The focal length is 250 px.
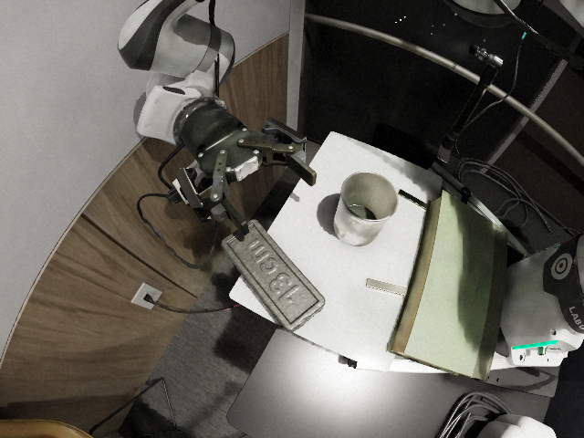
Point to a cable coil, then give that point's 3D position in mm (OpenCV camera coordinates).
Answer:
(448,422), at (218, 284, 225)

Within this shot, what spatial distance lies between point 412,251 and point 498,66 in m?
0.362

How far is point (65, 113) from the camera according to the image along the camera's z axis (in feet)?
0.949

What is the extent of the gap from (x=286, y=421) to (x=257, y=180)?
1.117 m

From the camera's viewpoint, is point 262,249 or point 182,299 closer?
point 262,249

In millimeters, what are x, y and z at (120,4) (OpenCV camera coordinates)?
(-302, -380, 260)

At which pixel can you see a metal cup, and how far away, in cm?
(376,199), 29.9 cm

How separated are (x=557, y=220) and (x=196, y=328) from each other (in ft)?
7.155

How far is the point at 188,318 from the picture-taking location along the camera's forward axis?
1.140 m

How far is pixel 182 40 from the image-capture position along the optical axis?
24.9 cm

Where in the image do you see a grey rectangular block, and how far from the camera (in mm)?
(272,262), 266 mm

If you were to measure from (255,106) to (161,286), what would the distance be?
76.4 centimetres

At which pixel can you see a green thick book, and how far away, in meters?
(464, 318), 0.229 meters

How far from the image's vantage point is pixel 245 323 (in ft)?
3.769

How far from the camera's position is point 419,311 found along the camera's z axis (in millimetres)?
228

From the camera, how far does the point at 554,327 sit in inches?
6.44

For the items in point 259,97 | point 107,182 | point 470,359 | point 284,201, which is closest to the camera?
point 470,359

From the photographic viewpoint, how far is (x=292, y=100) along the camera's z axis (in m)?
1.172

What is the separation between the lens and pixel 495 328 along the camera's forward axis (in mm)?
225

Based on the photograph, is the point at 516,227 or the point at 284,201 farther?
the point at 284,201

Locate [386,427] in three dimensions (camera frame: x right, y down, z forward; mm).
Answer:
(124, 275, 240)
